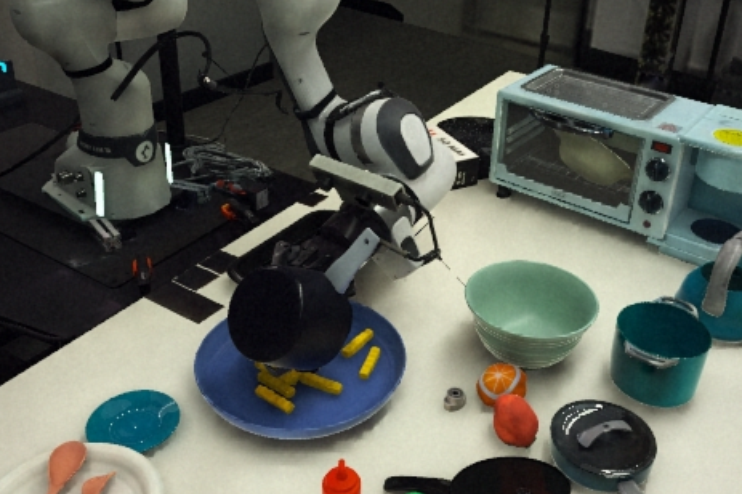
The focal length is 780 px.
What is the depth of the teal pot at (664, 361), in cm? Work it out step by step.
Real size ~ 10.8 cm
Edges: (612, 339), (705, 362)
Size in pixels = sqrt((705 - 612)**2 + (362 - 339)**2) = 96 px
Distance = focal length * real size / size in pixels = 780 * 10.8 / 96 = 87.8 cm
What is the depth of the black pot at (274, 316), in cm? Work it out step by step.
Real size ~ 11.1 cm
Edges: (297, 266), (331, 360)
Size in pixels = sqrt((331 - 297)**2 + (360 - 266)**2) = 100 px
Distance = focal length * real size / size in pixels = 780 * 11.1 / 100 = 86.6 cm
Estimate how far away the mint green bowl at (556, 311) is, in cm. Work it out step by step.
Real size ~ 16.0 cm
Edges: (487, 266), (572, 351)
Size in pixels = sqrt((572 - 487)**2 + (351 - 266)**2) = 120 px
Distance = focal length * real size / size in pixels = 780 * 16.0 / 120 = 104.0 cm
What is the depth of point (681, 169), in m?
1.207
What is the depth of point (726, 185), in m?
1.151
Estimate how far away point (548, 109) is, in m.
1.275
